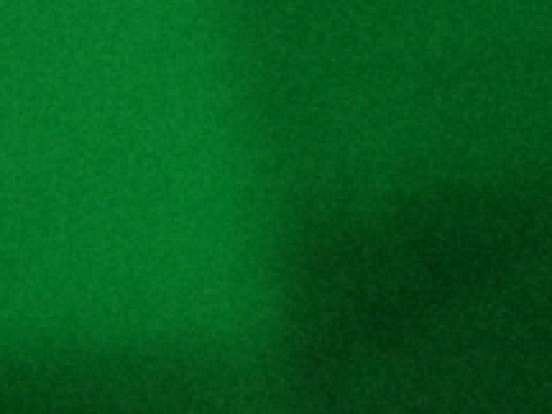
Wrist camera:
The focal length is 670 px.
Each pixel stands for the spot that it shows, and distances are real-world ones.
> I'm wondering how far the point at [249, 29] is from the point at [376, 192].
Straight line: 1.3 centimeters.
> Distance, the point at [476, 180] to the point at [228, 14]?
~1.8 centimeters
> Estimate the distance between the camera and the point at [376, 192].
4.4 centimeters.
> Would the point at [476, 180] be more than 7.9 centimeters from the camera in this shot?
No
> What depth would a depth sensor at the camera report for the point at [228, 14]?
It's roughly 3.9 centimeters from the lens.
